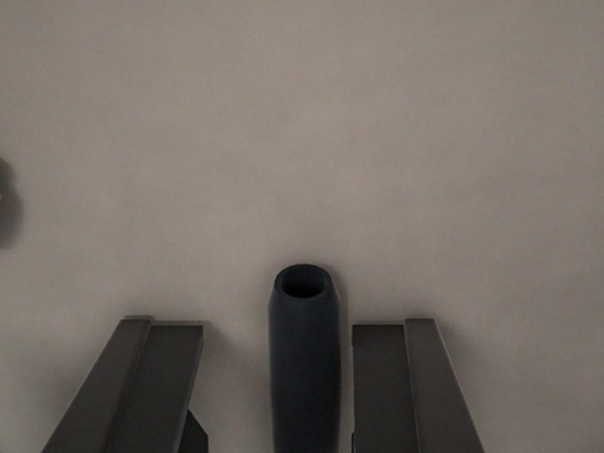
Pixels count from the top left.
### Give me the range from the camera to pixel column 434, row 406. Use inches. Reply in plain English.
About 5.4 inches from the camera.

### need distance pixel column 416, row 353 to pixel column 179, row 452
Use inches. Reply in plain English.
They're about 1.4 inches apart.

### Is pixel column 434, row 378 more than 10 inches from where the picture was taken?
no

